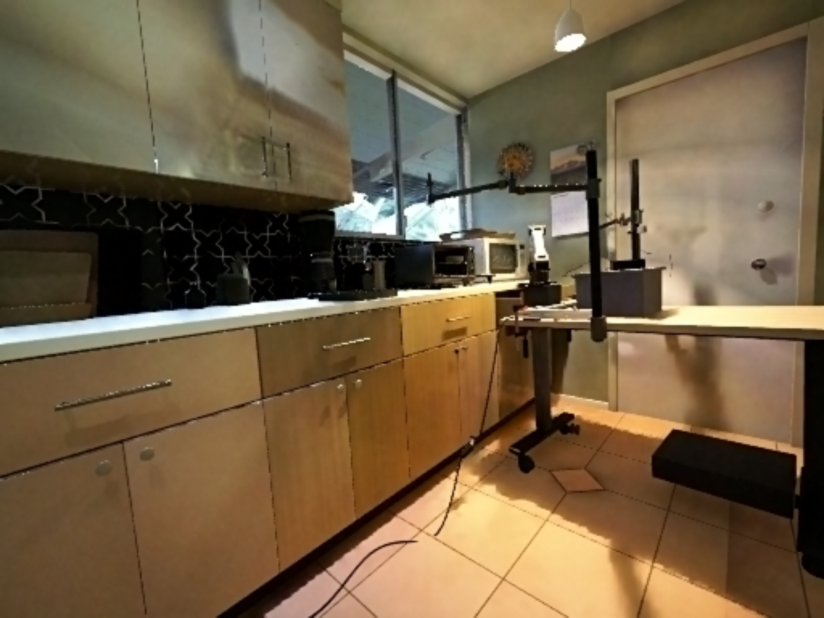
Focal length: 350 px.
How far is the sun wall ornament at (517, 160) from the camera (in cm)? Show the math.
True size ~ 25.9 cm
Opposite edges: (497, 160), (530, 160)
Apparent size = 530 - 497 = 33 px
Depth = focal length * true size / apparent size = 350 * 25.9 / 33 = 274.7 cm
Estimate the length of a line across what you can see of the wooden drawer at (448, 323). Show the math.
True size ~ 21.8 cm
Opposite edges: (445, 299), (451, 342)
Apparent size = sqrt((451 - 445)**2 + (342 - 299)**2) = 43 px
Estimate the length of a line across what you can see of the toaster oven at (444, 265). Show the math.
True size ~ 50.6 cm
Opposite edges: (394, 268), (474, 264)
Apparent size = sqrt((474 - 394)**2 + (268 - 264)**2) = 80 px
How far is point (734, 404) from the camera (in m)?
2.036
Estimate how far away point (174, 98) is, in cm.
110.0
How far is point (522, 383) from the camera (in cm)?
233.6
